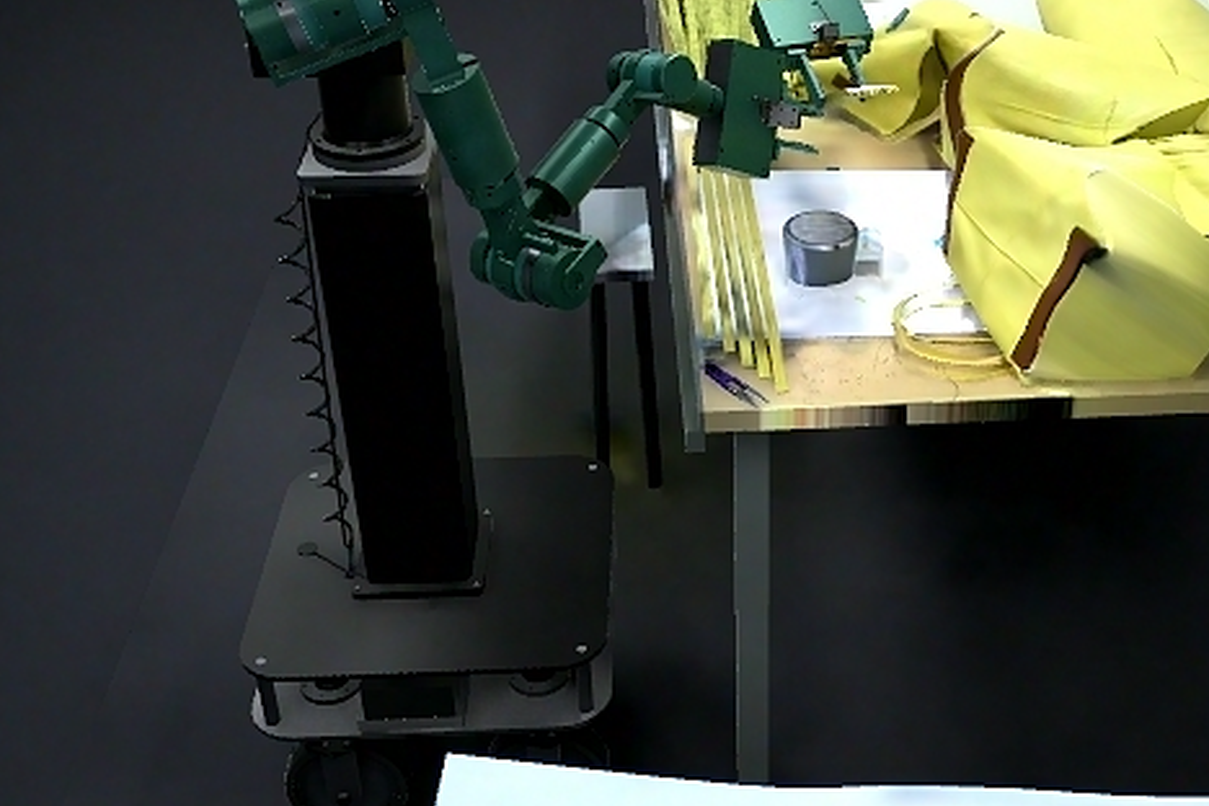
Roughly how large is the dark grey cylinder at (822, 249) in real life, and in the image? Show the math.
Physical size ≈ 13.5 cm
Edges: (783, 249), (882, 249)
Size in the image = 882 − 783 = 99 px
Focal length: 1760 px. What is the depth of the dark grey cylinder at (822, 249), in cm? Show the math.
Distance from the camera = focal length × physical size ÷ size in the image = 1760 × 13.5 ÷ 99 = 240.0 cm
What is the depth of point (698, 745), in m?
2.664
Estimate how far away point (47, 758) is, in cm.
262.1
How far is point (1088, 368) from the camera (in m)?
2.155
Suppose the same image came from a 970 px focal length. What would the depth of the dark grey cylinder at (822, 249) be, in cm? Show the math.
Distance from the camera = focal length × physical size ÷ size in the image = 970 × 13.5 ÷ 99 = 132.3 cm
